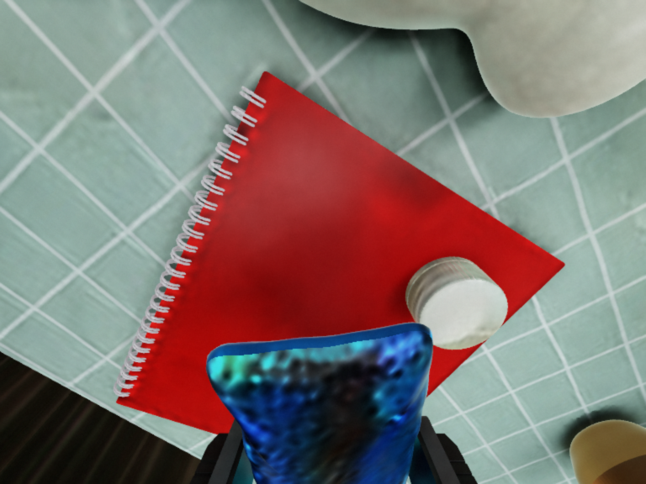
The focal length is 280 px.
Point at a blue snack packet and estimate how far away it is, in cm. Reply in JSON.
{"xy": [307, 391], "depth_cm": 6.8}
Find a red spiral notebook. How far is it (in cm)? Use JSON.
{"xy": [310, 259], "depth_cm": 13.6}
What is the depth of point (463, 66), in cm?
11.5
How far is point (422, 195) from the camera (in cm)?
12.5
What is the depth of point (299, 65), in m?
0.113
